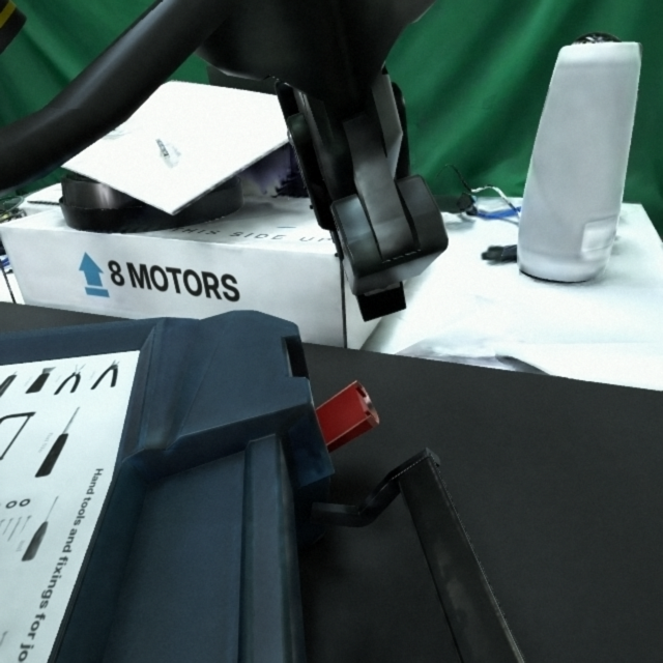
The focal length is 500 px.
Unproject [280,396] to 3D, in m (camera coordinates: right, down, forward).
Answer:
(-0.023, 0.029, 0.227)

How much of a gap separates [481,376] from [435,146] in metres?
0.887

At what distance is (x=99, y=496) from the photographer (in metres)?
0.178

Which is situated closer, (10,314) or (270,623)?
(270,623)

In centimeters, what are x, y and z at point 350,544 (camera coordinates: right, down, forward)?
(1.0, 11.0, 26.1)

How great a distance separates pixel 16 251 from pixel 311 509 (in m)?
0.514

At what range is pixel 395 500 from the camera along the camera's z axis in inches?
11.25

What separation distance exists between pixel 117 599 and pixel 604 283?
24.90 inches

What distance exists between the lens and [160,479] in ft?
0.654

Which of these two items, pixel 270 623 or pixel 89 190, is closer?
pixel 270 623

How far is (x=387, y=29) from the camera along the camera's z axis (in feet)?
0.387

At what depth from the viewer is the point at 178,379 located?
24.8 cm

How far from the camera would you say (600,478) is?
294 millimetres

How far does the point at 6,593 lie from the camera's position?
145mm

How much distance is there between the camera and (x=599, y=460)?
1.006 feet

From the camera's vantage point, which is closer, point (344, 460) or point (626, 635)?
point (626, 635)

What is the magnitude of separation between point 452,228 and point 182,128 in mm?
500

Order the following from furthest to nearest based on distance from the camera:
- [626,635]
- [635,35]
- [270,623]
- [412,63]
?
[412,63] → [635,35] → [626,635] → [270,623]

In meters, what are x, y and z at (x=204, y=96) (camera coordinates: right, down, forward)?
(-0.152, -0.280, 0.600)

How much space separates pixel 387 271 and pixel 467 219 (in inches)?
32.82

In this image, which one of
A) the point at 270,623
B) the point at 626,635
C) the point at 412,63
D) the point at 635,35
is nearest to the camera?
the point at 270,623

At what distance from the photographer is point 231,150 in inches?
18.67

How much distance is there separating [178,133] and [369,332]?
0.288m
